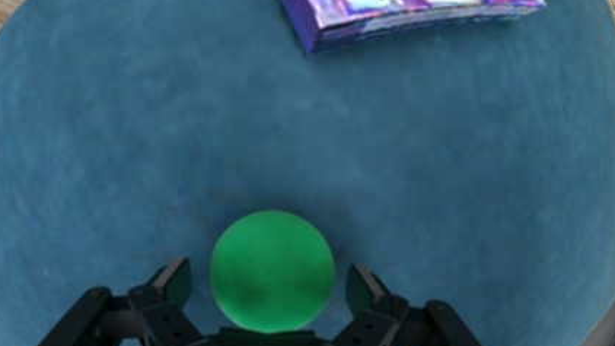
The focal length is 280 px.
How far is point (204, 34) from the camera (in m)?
0.14
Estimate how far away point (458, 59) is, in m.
0.14
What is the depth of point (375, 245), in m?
0.17
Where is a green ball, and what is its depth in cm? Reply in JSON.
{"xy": [257, 278], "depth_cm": 11.1}
